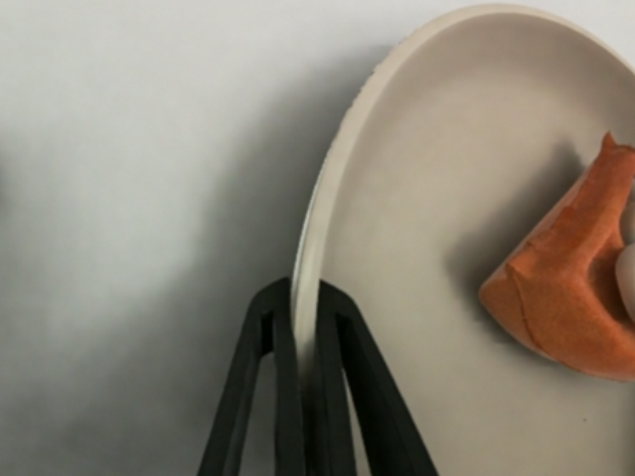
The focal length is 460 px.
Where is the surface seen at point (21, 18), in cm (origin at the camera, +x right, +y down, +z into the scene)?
(-10.2, -7.6, 12.1)

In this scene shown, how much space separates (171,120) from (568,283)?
11.9cm

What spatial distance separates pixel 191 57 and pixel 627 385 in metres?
0.202

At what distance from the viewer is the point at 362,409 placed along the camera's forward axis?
73 millimetres

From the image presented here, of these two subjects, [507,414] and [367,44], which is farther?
[367,44]

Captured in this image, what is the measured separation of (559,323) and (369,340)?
59 mm

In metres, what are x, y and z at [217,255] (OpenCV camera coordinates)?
(-0.028, 0.005, 0.126)

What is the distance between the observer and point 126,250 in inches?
4.66

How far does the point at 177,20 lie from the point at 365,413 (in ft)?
0.447

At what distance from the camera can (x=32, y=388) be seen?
0.332 ft

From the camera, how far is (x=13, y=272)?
0.348ft

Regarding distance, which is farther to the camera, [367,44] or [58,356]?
[367,44]

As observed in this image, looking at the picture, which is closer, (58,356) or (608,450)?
(58,356)

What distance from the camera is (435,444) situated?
0.367 ft

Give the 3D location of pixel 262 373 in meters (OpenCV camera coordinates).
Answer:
(-0.015, 0.038, 0.123)

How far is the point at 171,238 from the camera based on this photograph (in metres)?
0.123

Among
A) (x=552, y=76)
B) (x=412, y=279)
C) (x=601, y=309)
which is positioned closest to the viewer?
(x=601, y=309)

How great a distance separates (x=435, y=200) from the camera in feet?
0.419

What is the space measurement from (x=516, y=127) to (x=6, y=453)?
191 millimetres

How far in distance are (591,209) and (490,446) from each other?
72 mm

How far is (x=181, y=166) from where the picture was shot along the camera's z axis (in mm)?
129

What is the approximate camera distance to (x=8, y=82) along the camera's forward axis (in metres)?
0.116

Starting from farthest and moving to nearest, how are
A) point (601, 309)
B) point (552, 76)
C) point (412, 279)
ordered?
1. point (552, 76)
2. point (412, 279)
3. point (601, 309)
